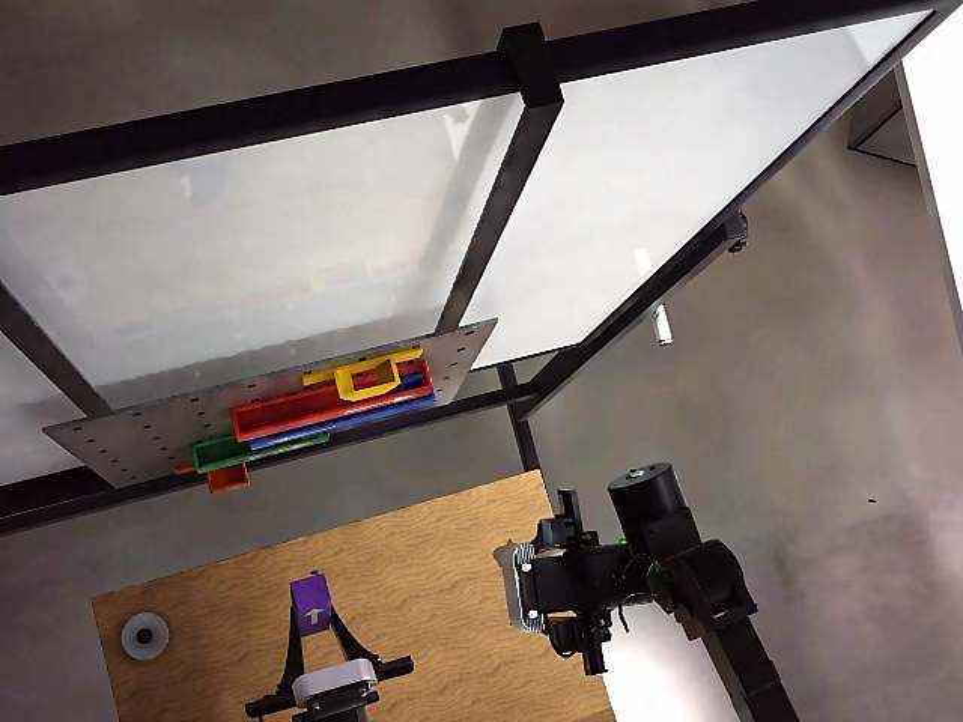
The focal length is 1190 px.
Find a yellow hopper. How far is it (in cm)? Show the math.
Pixel: (387, 366)
Opposite edges: (361, 361), (370, 397)
Span in pixels = √((370 − 361)² + (397 − 361)²) = 37 px
True span ≈ 3.3 cm
Depth = focal length × true span ÷ span in pixels = 1190 × 3.3 ÷ 37 = 106.1 cm
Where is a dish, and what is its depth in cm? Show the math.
Pixel: (152, 647)
Opposite edges: (145, 612), (145, 660)
Span in pixels = 660 − 612 = 48 px
True span ≈ 5.2 cm
Depth = focal length × true span ÷ span in pixels = 1190 × 5.2 ÷ 48 = 128.9 cm
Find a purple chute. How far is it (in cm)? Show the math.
Pixel: (313, 615)
Opposite edges: (293, 607), (330, 597)
Span in pixels = √((330 − 293)² + (607 − 597)²) = 38 px
True span ≈ 3.6 cm
Depth = focal length × true span ÷ span in pixels = 1190 × 3.6 ÷ 38 = 112.7 cm
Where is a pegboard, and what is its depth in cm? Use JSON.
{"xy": [116, 445], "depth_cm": 113.1}
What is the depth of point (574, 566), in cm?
107.3
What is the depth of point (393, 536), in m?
1.407
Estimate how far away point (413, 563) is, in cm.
140.4
